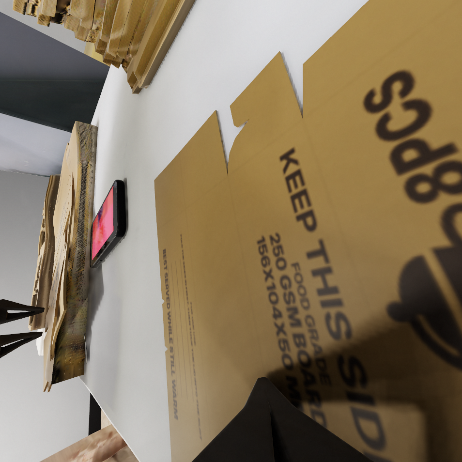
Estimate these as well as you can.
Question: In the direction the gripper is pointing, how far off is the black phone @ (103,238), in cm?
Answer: 20.6

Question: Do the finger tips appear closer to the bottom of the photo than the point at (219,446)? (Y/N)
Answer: N.

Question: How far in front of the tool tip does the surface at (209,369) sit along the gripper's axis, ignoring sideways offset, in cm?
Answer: 3.0

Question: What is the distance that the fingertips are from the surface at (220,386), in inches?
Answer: 1.3

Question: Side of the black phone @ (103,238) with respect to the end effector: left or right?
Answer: left

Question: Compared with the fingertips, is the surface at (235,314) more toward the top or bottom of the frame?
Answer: Top.

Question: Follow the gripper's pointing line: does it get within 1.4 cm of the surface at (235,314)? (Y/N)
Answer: N.

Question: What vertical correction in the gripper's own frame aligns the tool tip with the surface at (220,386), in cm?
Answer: down by 1.3

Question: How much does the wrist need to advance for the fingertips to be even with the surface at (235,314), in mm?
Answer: 17

